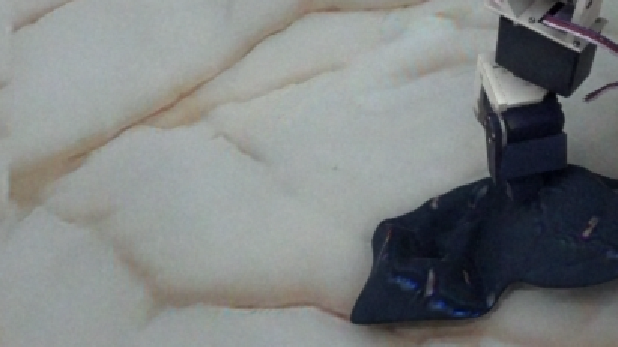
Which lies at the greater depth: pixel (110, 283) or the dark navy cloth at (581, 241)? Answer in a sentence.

In terms of distance to the camera, between pixel (110, 283) and the dark navy cloth at (581, 241) the larger belongs to pixel (110, 283).

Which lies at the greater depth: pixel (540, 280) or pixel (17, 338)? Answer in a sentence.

In terms of distance to the camera, between pixel (540, 280) and pixel (17, 338) the larger belongs to pixel (17, 338).

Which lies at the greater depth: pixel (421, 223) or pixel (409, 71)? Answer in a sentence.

In terms of distance to the camera, between pixel (421, 223) and pixel (409, 71) the larger belongs to pixel (409, 71).

